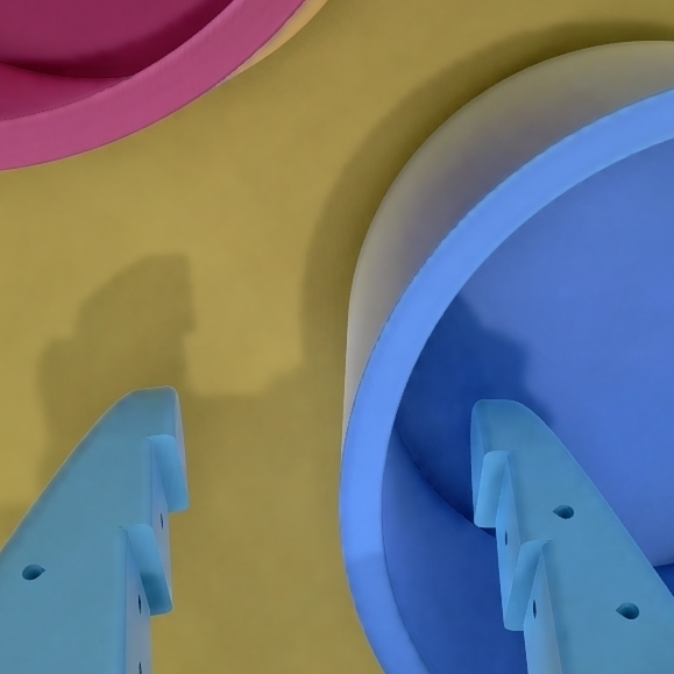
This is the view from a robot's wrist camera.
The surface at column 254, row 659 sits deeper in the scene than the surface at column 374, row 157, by 25 mm.
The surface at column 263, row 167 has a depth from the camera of 143 mm.
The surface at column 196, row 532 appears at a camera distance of 160 mm.
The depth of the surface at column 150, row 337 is 151 mm.
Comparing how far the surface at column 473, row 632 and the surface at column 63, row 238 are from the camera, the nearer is the surface at column 473, row 632.
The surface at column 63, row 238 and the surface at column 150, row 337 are 18 mm apart.
